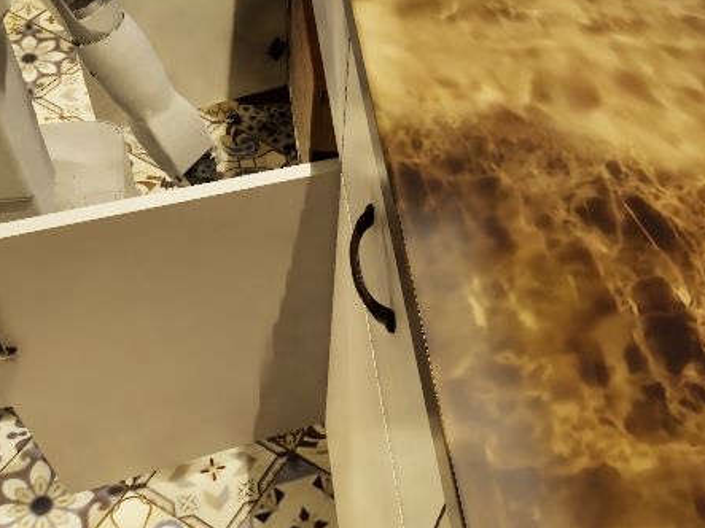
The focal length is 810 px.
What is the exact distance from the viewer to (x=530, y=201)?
23.46 inches

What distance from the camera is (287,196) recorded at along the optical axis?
92.3 cm

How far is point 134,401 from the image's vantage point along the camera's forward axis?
118.1 centimetres

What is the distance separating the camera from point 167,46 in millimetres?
1725

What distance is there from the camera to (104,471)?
1329 mm

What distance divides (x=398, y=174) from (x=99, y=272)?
18.01 inches

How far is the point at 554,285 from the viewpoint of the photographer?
1.813 feet

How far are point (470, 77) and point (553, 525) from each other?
1.223ft

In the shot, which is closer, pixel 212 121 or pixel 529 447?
pixel 529 447

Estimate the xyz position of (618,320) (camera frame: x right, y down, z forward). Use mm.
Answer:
(179, 38, 539)

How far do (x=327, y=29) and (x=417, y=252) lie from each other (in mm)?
463

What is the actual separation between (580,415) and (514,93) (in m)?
0.288

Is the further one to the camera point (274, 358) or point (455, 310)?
point (274, 358)

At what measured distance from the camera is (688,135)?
2.121ft

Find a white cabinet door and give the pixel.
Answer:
(217, 350)

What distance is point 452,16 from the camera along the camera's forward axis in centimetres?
71.6

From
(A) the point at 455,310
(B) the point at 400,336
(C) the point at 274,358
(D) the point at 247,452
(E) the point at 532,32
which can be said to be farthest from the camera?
(D) the point at 247,452

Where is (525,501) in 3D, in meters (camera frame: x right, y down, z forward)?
(0.100, 0.137, 0.463)
